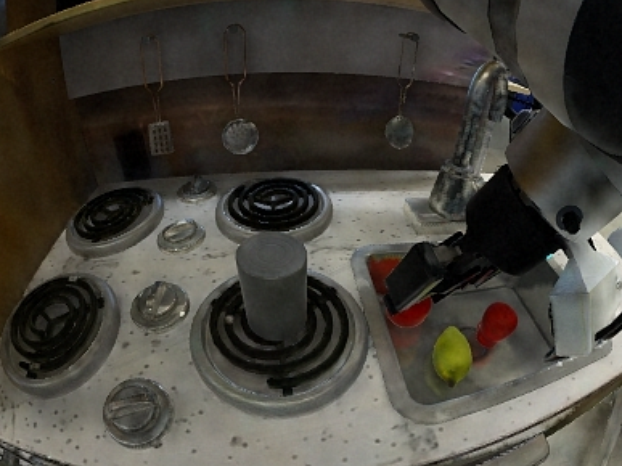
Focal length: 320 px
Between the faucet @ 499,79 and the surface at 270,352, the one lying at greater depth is the faucet @ 499,79.
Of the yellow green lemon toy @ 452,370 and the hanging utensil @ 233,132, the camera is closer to the yellow green lemon toy.
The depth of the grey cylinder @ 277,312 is 18.7 centimetres.
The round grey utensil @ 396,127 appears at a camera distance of 35.9 centimetres.
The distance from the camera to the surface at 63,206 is 32.2 centimetres.
